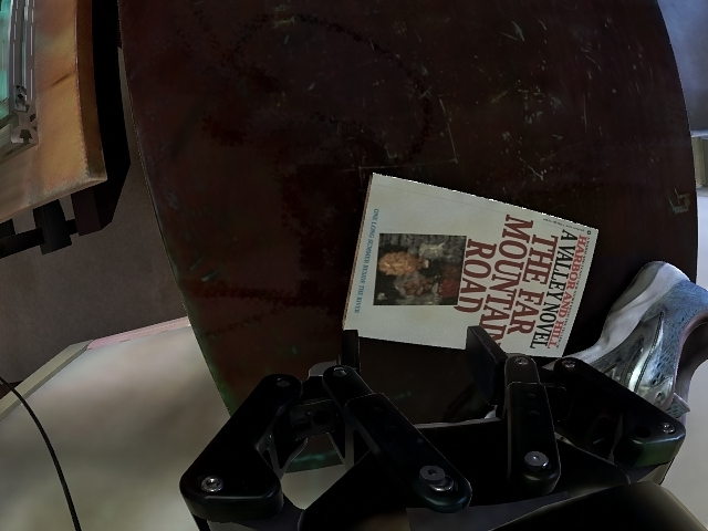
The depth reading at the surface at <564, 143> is 236 millimeters.
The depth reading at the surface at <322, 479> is 348 millimeters.
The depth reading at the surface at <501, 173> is 239 millimeters.
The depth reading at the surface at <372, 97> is 223 millimeters.
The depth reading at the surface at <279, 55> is 213 millimeters.
